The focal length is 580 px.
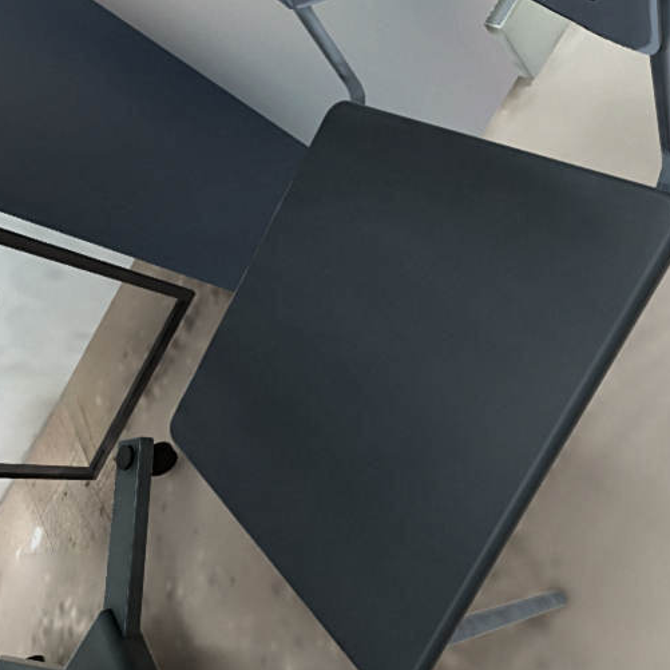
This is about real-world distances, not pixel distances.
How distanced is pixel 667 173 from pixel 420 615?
1.301ft

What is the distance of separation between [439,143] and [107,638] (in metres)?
1.157

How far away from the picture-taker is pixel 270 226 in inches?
27.36

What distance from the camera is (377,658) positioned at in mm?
495

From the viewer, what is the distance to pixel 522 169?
1.644 feet

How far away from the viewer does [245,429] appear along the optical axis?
2.132ft

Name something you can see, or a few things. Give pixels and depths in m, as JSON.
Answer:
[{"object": "dark grey chair", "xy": [445, 332], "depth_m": 0.516}]

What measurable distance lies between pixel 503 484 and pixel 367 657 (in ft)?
0.625

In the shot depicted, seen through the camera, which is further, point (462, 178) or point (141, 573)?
point (141, 573)

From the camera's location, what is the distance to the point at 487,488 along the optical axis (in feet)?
1.525

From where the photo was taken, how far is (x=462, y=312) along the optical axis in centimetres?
51.0

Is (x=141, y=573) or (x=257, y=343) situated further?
(x=141, y=573)

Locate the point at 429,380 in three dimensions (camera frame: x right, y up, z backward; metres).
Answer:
(0.084, -0.040, -0.517)

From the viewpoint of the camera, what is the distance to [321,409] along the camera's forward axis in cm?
58.8

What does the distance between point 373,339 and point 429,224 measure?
4.82 inches

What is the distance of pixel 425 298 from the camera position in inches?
21.13

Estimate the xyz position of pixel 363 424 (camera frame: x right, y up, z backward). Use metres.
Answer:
(0.026, -0.084, -0.552)

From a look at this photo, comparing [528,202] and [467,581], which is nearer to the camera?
[467,581]
